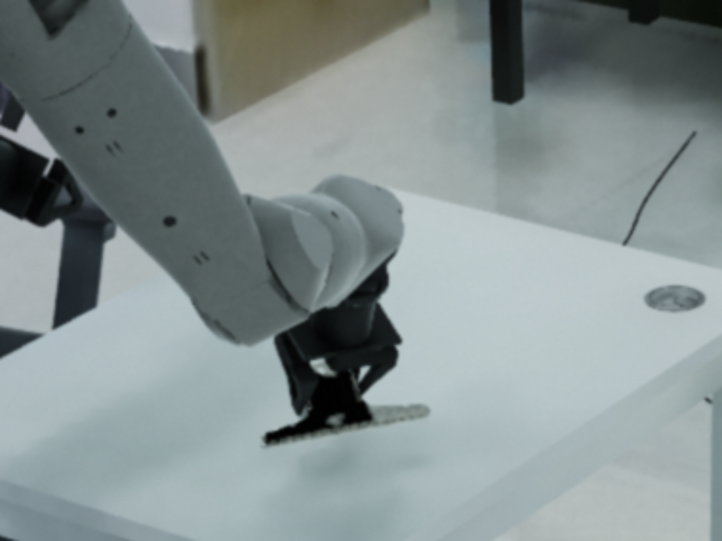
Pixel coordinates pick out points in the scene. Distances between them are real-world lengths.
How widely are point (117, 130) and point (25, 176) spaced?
776mm

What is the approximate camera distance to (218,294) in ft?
11.525

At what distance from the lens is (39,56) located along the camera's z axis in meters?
3.334

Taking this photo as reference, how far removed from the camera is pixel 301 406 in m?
4.115

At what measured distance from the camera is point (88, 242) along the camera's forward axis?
5.112 metres

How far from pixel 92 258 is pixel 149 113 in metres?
1.744

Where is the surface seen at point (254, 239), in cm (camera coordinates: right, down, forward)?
(-8.7, -2.6, 349.8)

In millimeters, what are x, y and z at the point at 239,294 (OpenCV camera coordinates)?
(-100, 20, 3518)

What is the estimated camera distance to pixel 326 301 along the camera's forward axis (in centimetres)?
372.8

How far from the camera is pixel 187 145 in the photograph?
11.226 feet

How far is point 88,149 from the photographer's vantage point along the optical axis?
133.65 inches

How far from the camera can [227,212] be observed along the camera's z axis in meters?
3.466

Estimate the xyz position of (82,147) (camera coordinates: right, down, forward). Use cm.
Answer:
(-22.1, -9.8, 339.5)

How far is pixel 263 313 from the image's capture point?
354.3cm
